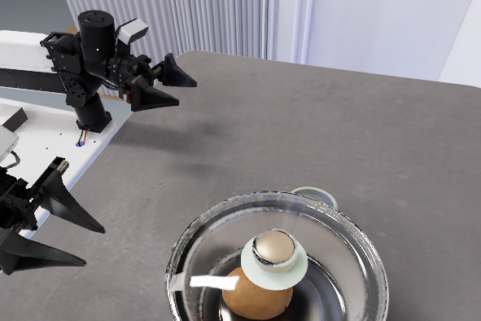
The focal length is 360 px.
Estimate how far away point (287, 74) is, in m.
0.911
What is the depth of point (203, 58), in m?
0.999
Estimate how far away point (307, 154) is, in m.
0.719
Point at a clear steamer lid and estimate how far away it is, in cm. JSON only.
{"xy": [309, 279], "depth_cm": 37.0}
